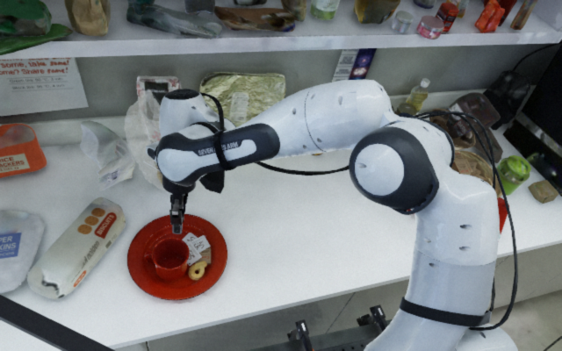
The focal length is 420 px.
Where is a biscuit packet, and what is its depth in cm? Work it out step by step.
Position in the image: (70, 265)
Endpoints: (61, 235), (95, 264)
Size in pixels = sqrt((95 - 61)^2 + (264 - 235)^2) = 45 px
Physical size: about 11.1 cm
Distance from the camera = focal length * physical size / size in pixels = 420 * 11.1 / 45 = 103.6 cm
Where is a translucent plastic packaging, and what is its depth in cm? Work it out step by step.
Position in the image: (122, 164)
Endpoints: (92, 121), (119, 181)
Size in pixels = sqrt((119 - 92)^2 + (181 - 121)^2) = 66 px
Physical size: about 19.1 cm
Distance from the camera = focal length * physical size / size in pixels = 420 * 19.1 / 66 = 121.5 cm
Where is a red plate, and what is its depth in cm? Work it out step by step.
Position in the image: (192, 223)
Endpoints: (127, 257), (227, 257)
Size in pixels = 227 - 127 = 100 px
Physical size: about 25.8 cm
Distance from the camera = focal length * physical size / size in pixels = 420 * 25.8 / 100 = 108.4 cm
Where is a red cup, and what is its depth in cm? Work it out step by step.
Position in the image: (171, 253)
Endpoints: (158, 242), (183, 273)
Size in pixels = sqrt((183 - 158)^2 + (273 - 242)^2) = 40 px
Physical size: about 10.5 cm
Distance from the camera = focal length * physical size / size in pixels = 420 * 10.5 / 40 = 110.2 cm
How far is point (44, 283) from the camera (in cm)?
95.1
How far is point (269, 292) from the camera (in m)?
1.104
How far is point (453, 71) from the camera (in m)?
1.600
